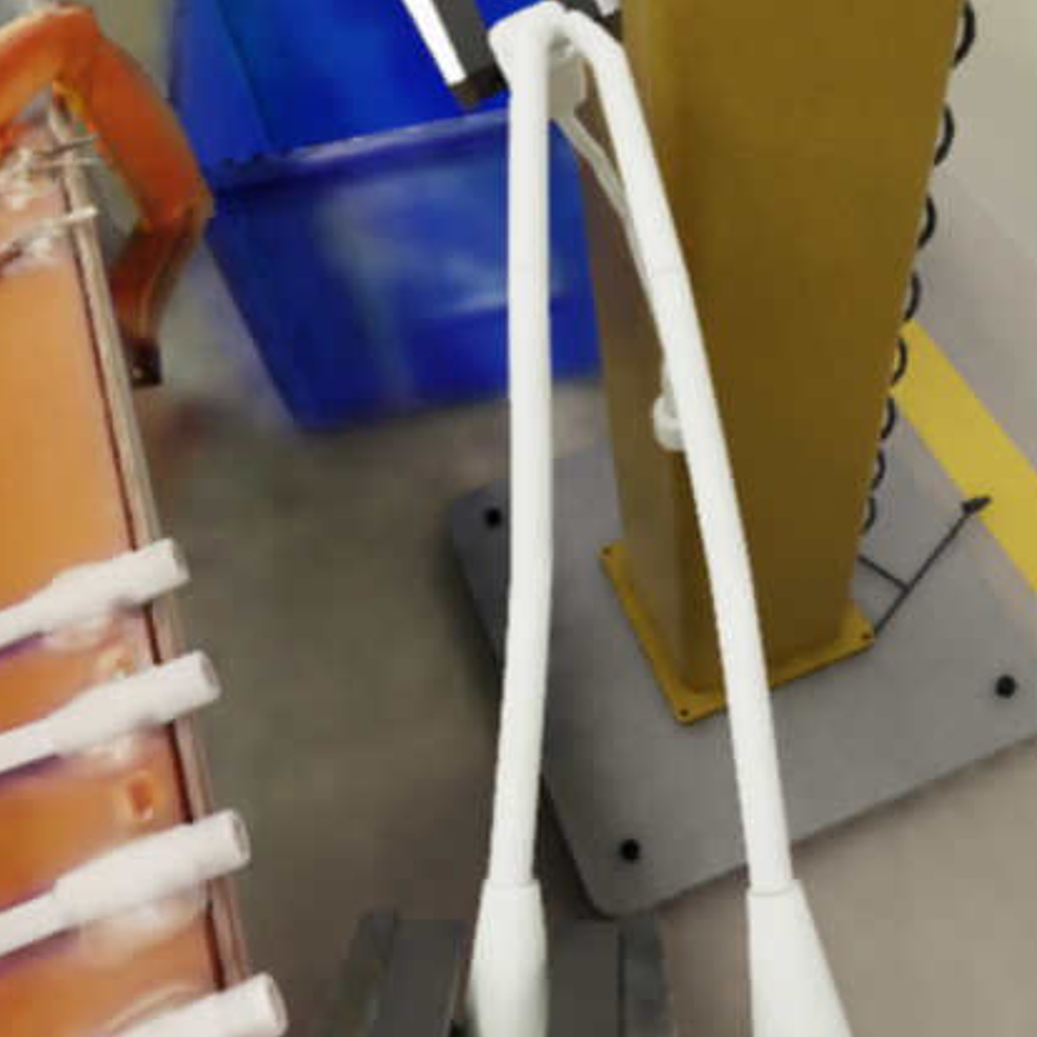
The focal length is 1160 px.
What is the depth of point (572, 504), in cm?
116.3
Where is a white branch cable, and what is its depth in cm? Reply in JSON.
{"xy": [522, 186], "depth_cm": 14.3}
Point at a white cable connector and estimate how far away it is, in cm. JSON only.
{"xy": [807, 1015], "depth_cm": 12.5}
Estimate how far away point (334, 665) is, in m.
1.117
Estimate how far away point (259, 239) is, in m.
1.060
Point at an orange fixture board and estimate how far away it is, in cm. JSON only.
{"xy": [38, 935], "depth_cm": 24.0}
